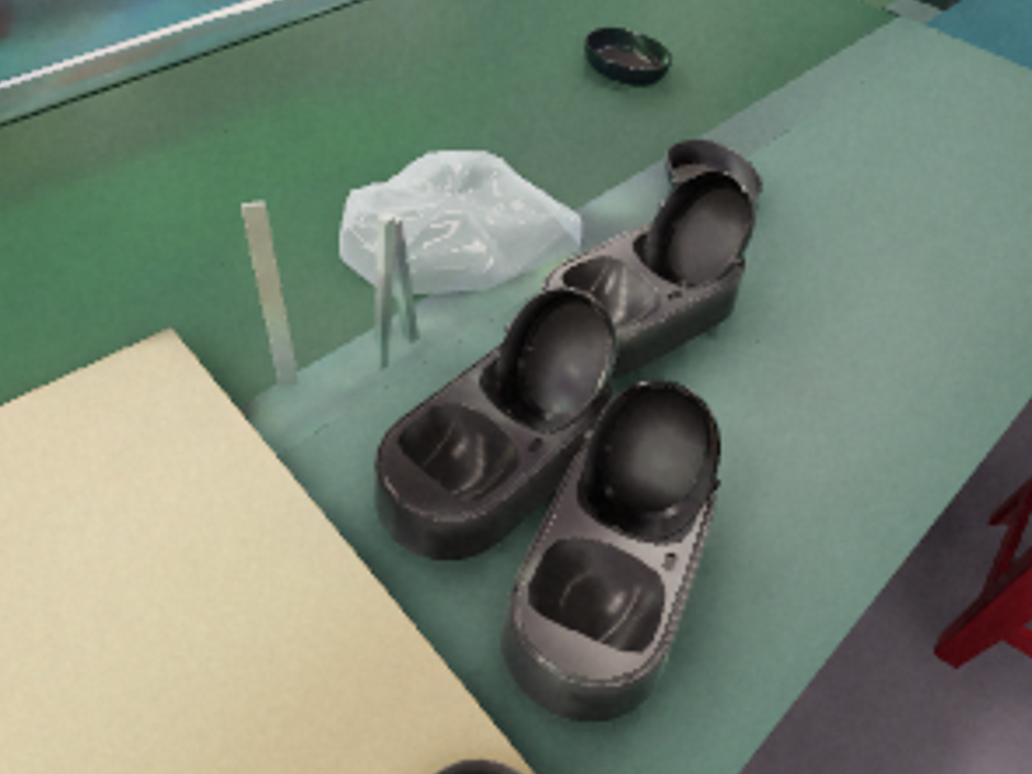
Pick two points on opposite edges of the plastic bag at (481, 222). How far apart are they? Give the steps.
Physical size ≈ 18.8 cm
Opposite edges: (342, 222), (579, 222)
Apparent size = 579 − 342 = 237 px
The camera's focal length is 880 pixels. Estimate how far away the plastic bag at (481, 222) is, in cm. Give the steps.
Distance from the camera = focal length × physical size ÷ apparent size = 880 × 18.8 ÷ 237 = 69.8 cm
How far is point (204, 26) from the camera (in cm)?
93.9
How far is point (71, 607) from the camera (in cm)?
47.1
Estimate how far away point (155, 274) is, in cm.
67.9
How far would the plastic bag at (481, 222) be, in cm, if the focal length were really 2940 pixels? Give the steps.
Distance from the camera = focal length × physical size ÷ apparent size = 2940 × 18.8 ÷ 237 = 233.2 cm
